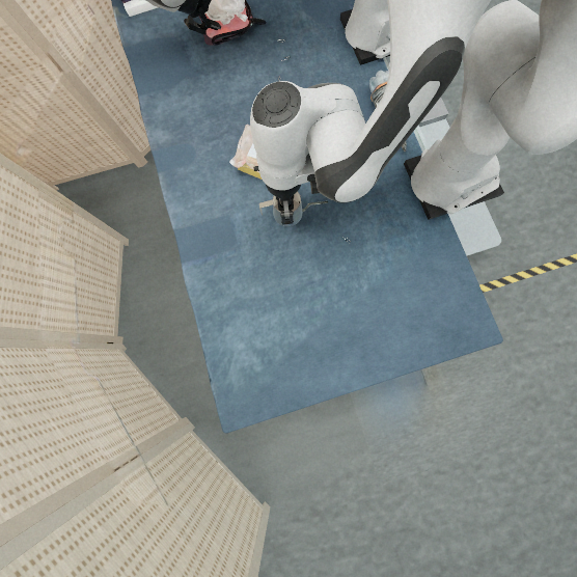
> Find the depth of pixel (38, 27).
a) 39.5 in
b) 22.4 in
a
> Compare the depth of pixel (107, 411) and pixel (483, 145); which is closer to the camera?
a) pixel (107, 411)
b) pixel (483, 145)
b
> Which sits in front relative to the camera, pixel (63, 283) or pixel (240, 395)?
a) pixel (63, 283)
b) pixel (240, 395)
b
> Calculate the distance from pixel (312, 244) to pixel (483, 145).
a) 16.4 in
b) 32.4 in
a
